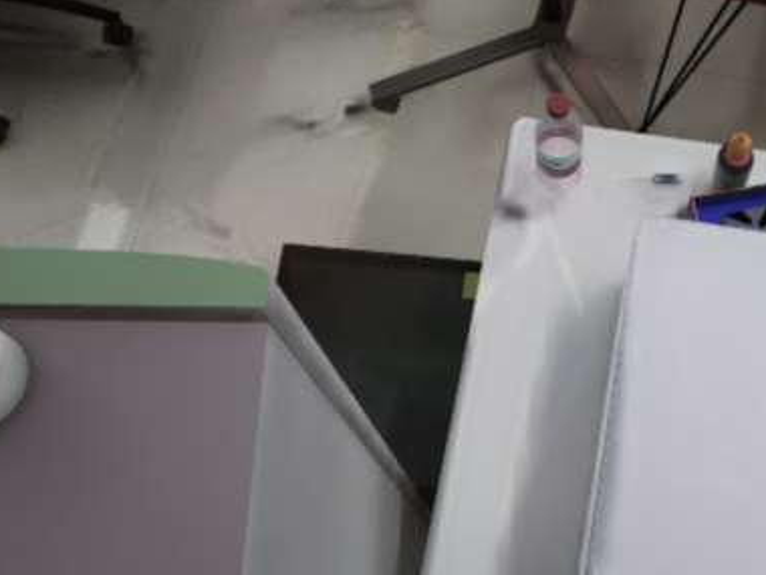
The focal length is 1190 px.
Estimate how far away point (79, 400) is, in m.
0.961
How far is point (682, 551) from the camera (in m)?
1.337
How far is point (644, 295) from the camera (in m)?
1.459
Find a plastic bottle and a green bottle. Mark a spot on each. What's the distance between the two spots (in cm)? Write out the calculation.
Plastic bottle: pixel (551, 142), depth: about 164.6 cm
Green bottle: pixel (730, 172), depth: about 168.1 cm
Offset in the image plane: about 25.9 cm
Depth offset = 168.1 - 164.6 = 3.5 cm
Distance = sqrt(offset in the image plane^2 + depth offset^2) = sqrt(25.9^2 + 3.5^2) = 26.1 cm
